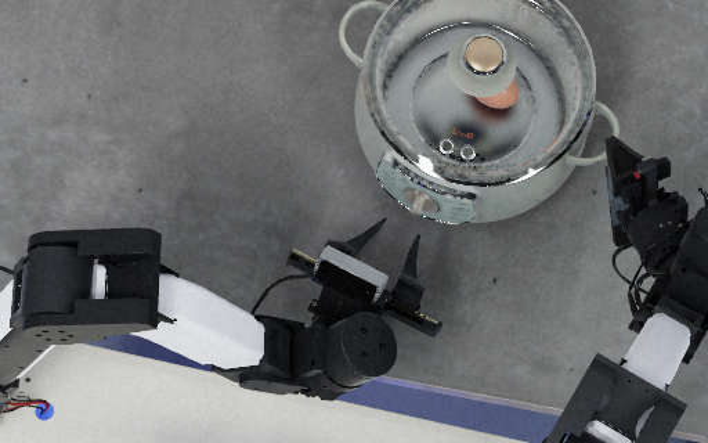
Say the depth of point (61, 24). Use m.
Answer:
2.18 metres
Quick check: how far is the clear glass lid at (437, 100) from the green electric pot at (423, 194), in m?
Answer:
0.10 metres
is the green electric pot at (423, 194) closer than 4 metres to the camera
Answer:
Yep
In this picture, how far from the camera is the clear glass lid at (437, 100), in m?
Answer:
1.99 metres
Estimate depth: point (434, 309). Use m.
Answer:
2.09 metres
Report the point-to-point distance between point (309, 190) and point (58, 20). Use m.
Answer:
0.34 metres
